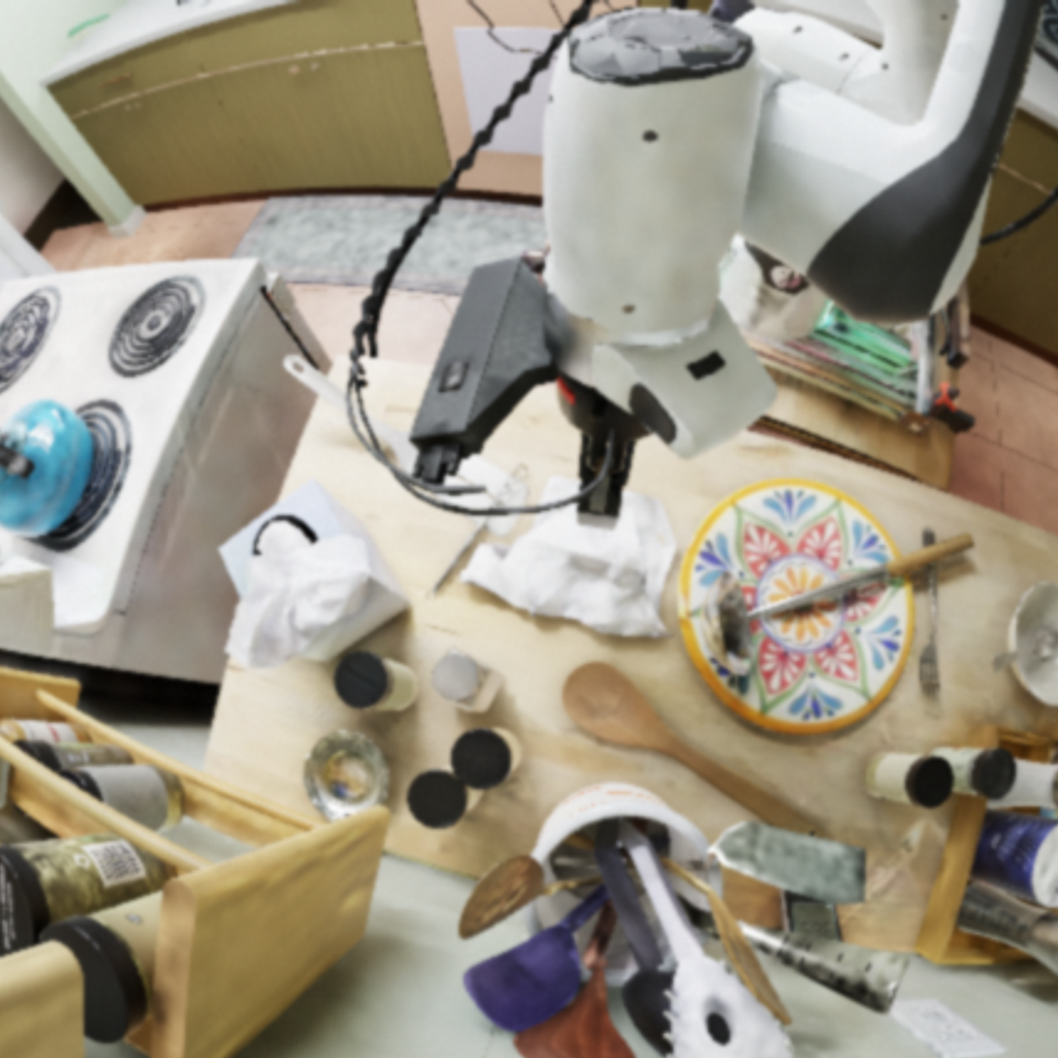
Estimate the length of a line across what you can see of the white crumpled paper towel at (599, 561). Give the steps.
Physical size: about 19.9 cm
Opposite edges: (473, 554), (670, 566)
Size in pixels = sqrt((670 - 473)^2 + (566 - 554)^2) = 197 px
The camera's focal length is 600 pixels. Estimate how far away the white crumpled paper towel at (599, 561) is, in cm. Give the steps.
Depth = focal length * physical size / size in pixels = 600 * 19.9 / 197 = 60.6 cm
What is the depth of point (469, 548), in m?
0.61
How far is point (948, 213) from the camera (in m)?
0.17
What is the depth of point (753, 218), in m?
0.23
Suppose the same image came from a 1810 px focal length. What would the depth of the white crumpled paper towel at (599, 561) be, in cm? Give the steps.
Depth = focal length * physical size / size in pixels = 1810 * 19.9 / 197 = 182.8 cm
